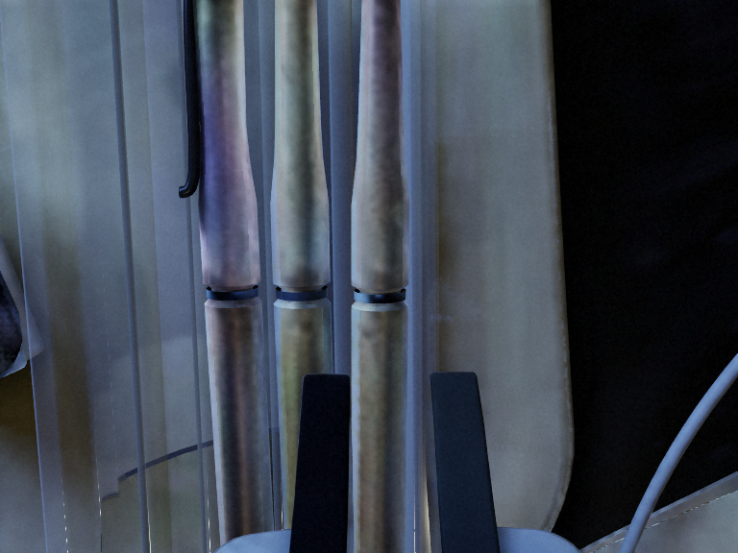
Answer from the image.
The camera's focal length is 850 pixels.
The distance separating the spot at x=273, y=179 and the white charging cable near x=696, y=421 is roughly 10 centimeters.
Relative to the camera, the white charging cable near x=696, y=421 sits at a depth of 17 centimeters.
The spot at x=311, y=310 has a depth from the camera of 15 centimeters.
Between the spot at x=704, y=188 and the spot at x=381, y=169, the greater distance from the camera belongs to the spot at x=704, y=188.
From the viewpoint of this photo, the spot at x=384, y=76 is 15 centimeters away.
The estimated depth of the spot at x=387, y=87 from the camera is 15 centimeters.
